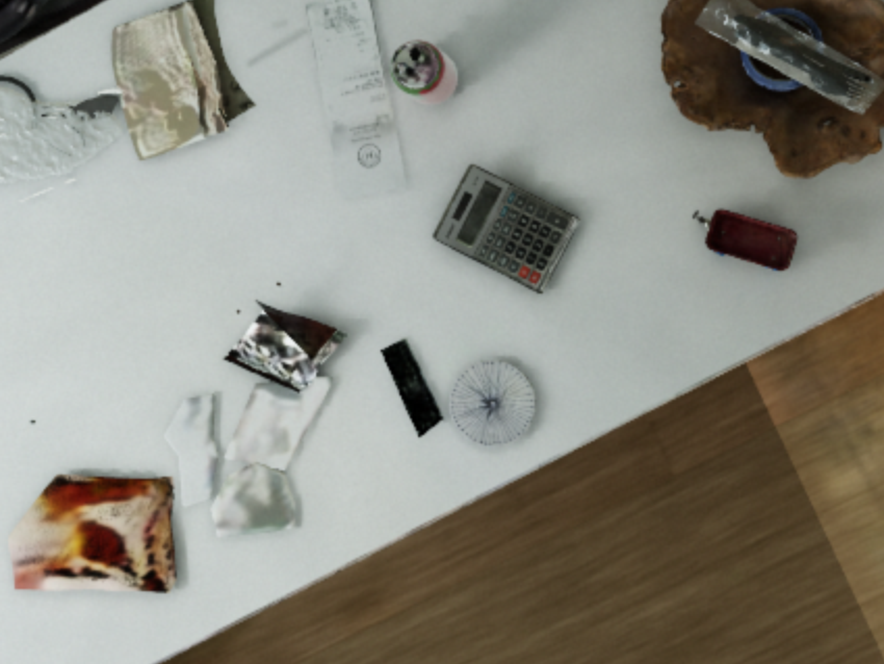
the grey calculator near <529, 244> depth (feet) = 11
viewer distance to the angular white-grey wrapper near <192, 444> (feet) = 11
straight-line distance the black strip near <412, 373> to the angular white-grey wrapper near <192, 444> (feet) = 1
